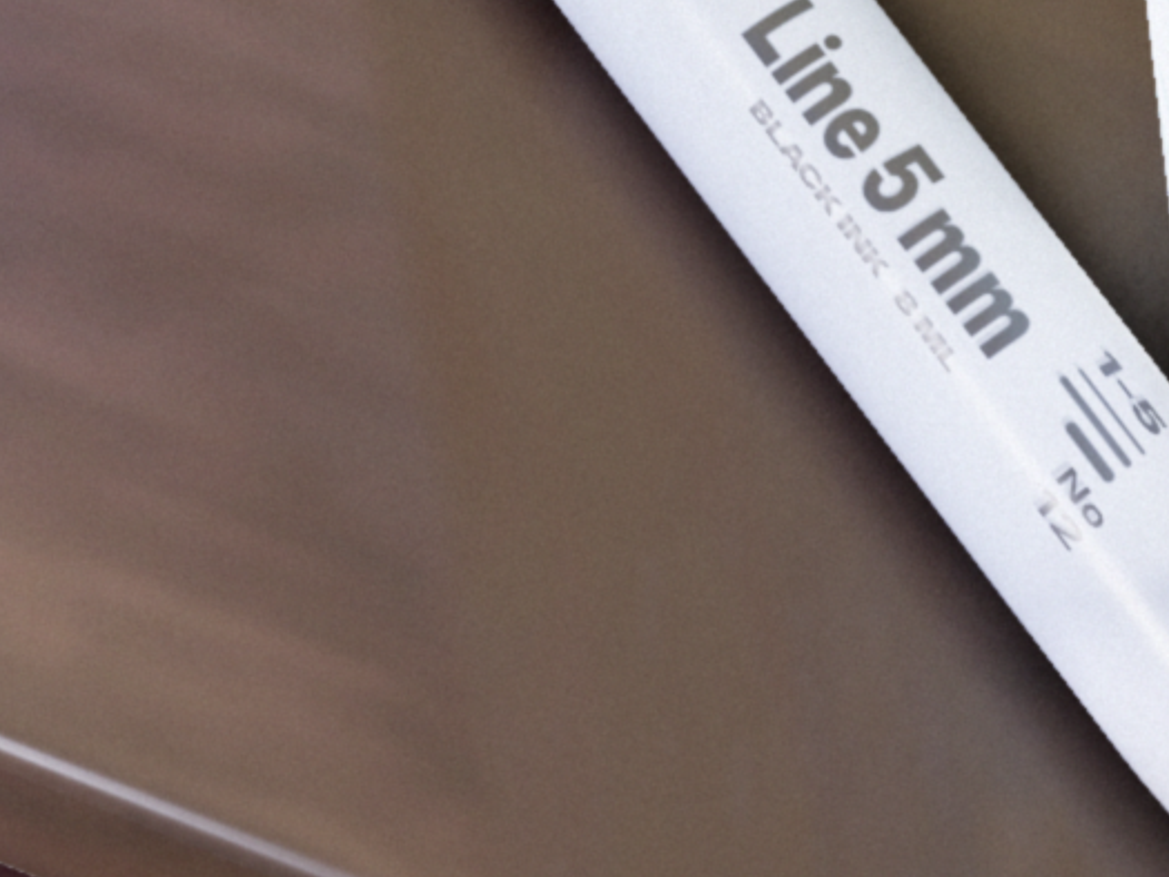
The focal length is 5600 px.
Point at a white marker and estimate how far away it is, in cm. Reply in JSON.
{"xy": [1025, 415], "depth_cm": 37.2}
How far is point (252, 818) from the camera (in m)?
0.382
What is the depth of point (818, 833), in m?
0.382
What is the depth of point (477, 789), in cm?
38.3
